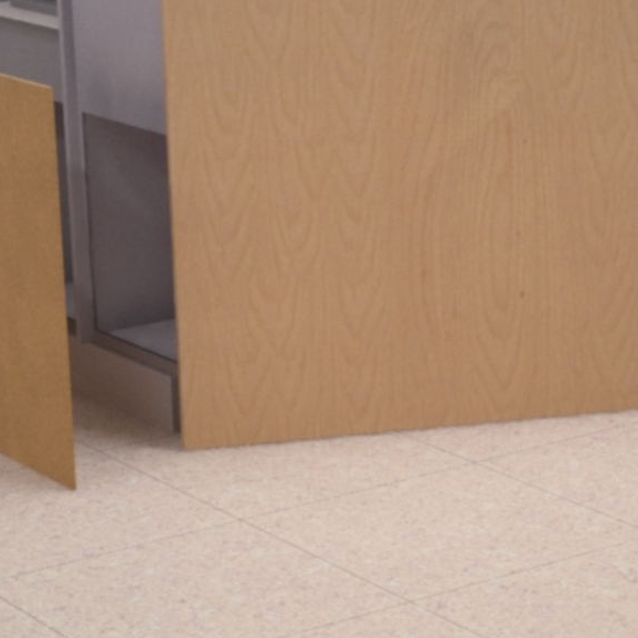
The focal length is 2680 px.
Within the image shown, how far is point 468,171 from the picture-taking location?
9.917 feet

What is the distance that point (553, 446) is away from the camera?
3015mm

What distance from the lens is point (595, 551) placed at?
2679mm

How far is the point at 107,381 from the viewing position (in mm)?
3225

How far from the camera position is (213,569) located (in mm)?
2667

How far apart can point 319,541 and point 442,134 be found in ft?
1.739

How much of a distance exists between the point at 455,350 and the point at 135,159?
0.473m

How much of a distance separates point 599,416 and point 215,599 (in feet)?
2.304

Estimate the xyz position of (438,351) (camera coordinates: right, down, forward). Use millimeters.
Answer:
(137, 37, 3069)

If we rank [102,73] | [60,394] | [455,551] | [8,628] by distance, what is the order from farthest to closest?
1. [102,73]
2. [60,394]
3. [455,551]
4. [8,628]

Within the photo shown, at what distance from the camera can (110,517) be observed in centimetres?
283.0

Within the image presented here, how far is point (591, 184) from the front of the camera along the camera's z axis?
3.055 m

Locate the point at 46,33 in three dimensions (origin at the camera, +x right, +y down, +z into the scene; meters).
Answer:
(-0.327, -0.342, 3.217)

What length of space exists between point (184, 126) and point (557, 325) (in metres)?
0.497

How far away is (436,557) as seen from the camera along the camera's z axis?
267.6 centimetres

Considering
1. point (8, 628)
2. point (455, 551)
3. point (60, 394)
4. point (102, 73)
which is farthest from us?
point (102, 73)

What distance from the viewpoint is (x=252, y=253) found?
2997mm

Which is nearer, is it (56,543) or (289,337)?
(56,543)

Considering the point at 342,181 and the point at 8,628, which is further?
the point at 342,181

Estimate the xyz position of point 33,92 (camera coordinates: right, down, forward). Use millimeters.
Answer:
(-301, -239, 2830)

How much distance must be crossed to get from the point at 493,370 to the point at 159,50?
1.743ft

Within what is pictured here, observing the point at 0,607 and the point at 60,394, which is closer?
the point at 0,607

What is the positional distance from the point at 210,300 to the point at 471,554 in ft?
1.617
